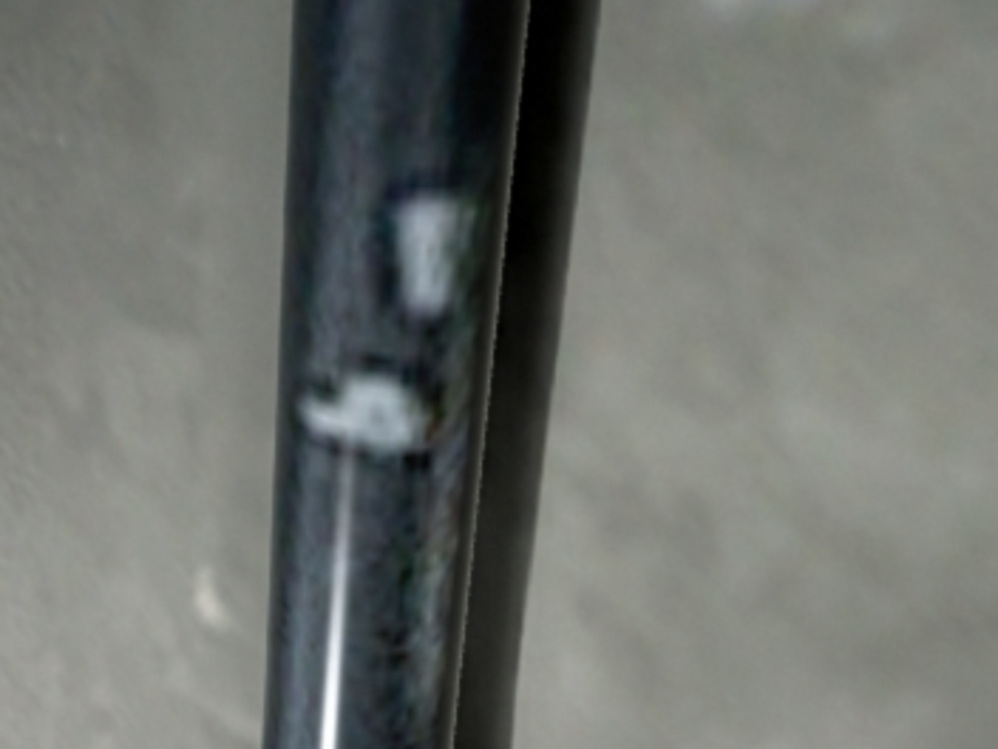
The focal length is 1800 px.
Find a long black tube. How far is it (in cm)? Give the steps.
Location: (398, 480)
Endpoints: (272, 461), (481, 474)
Size in pixels = sqrt((481 - 272)**2 + (474 - 461)**2) = 209 px
True size ~ 2.1 cm
Depth = focal length * true size / size in pixels = 1800 * 2.1 / 209 = 18.1 cm
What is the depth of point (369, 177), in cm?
15.8
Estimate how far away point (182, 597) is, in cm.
23.2
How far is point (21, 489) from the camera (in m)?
0.244
